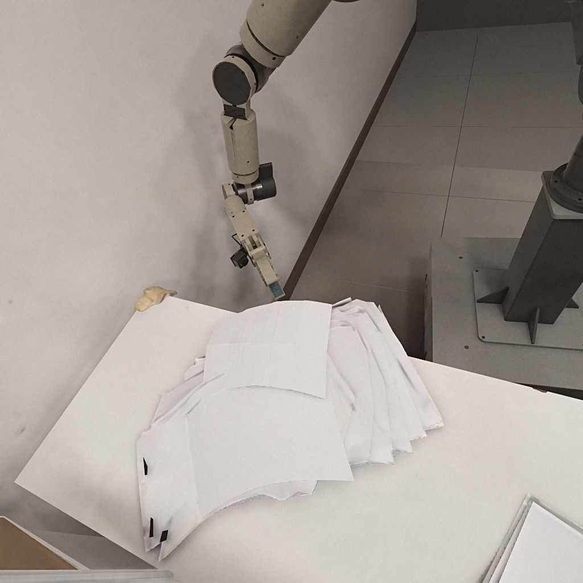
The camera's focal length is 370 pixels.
**How far from the paper sheets at pixel <511, 544> is pixel <382, 232>? Give it in mm. Digits only.**
1422

**Is the gap between the camera and the paper sheets at pixel <511, 544> smaller than 720mm?**
yes

**What's the camera's distance to pixel <347, 394>? Give it in mm. Digits only.**
518

**What distance separates pixel <327, 173> from the camera? Give it in mm. Digits only.**
1745

